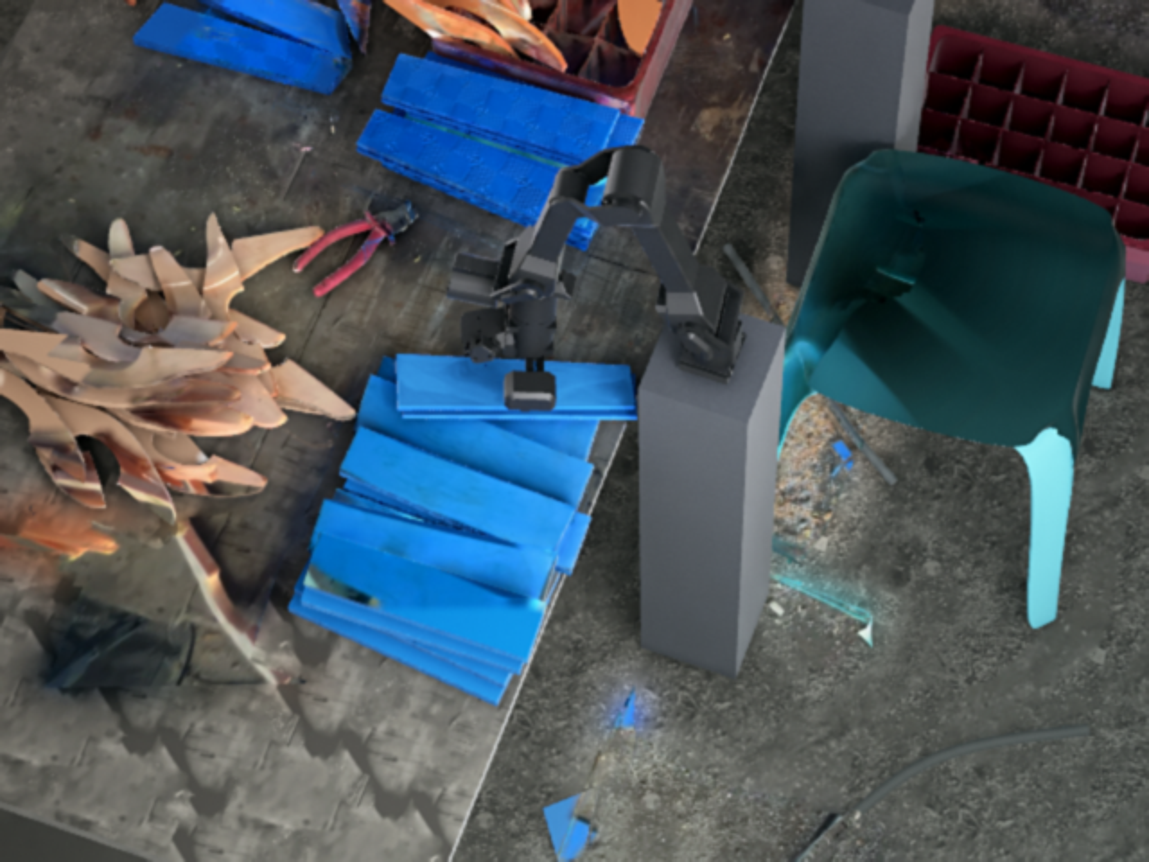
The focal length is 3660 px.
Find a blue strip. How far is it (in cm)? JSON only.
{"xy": [444, 595], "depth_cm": 436.9}
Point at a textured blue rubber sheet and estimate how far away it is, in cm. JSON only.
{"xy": [433, 155], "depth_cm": 461.0}
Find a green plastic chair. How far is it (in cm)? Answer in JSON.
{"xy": [907, 248], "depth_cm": 481.7}
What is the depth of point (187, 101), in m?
4.767
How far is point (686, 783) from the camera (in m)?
5.018
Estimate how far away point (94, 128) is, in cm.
475.1
